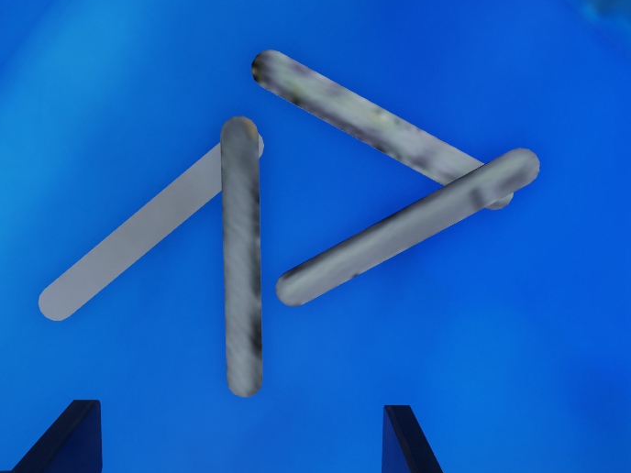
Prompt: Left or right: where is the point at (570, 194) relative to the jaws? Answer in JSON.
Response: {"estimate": "right"}

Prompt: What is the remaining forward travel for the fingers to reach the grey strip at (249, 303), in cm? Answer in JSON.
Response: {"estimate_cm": 4.4}

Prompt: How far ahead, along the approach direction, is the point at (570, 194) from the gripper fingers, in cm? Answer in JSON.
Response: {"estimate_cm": 4.7}

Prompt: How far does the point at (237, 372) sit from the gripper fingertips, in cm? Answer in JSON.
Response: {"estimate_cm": 4.5}

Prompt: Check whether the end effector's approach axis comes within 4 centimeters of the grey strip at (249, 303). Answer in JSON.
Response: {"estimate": true}

